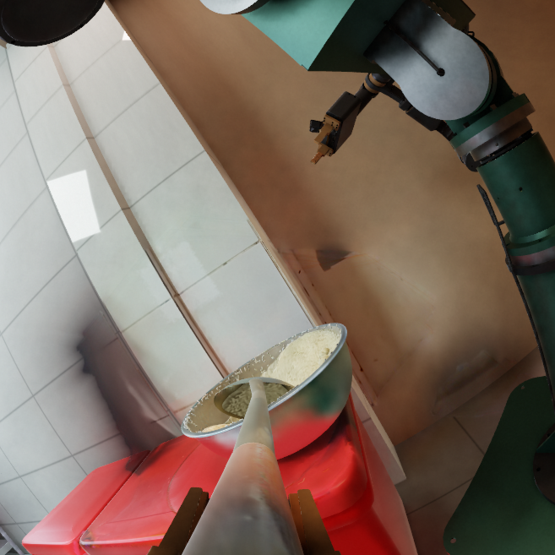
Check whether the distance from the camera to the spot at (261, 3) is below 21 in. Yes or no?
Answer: Yes.
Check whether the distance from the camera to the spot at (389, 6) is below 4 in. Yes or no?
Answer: No.
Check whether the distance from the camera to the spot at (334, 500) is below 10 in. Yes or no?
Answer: No.
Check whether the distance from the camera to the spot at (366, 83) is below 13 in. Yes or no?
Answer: No.
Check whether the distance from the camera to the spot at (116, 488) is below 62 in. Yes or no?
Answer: Yes.
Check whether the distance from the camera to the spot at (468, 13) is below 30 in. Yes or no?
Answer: Yes.
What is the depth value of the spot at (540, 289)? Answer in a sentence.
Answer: That's 11.6 in.
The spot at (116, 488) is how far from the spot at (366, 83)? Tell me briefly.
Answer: Looks like 50.3 in.
